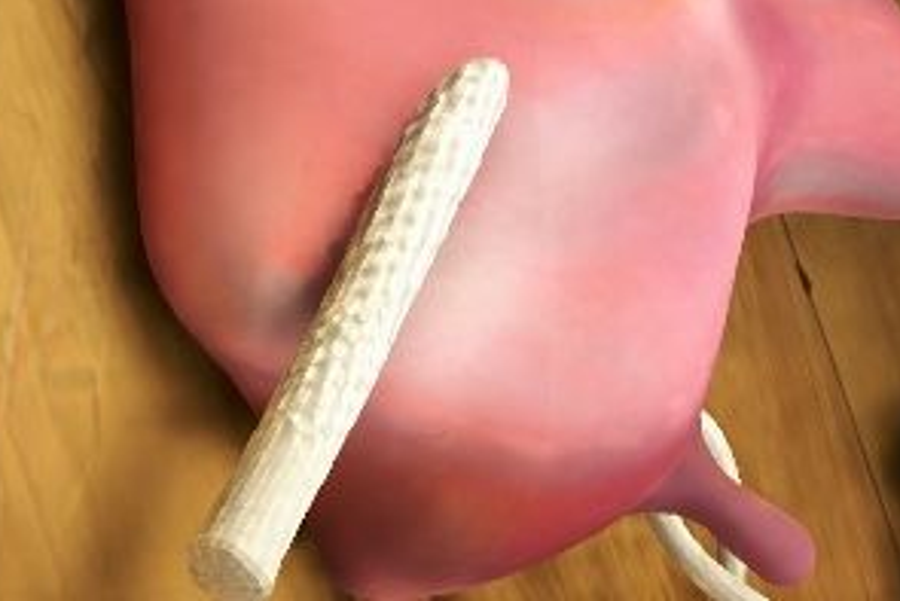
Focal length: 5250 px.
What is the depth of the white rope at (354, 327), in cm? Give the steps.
Physical size ~ 1.3 cm
Edges: (320, 311), (390, 345)
Size in the image = sqrt((390 - 320)**2 + (345 - 311)**2) = 78 px
Distance = focal length * physical size / size in the image = 5250 * 1.3 / 78 = 87.5 cm
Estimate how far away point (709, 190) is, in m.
0.915
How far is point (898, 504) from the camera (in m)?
1.115
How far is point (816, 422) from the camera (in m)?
1.092
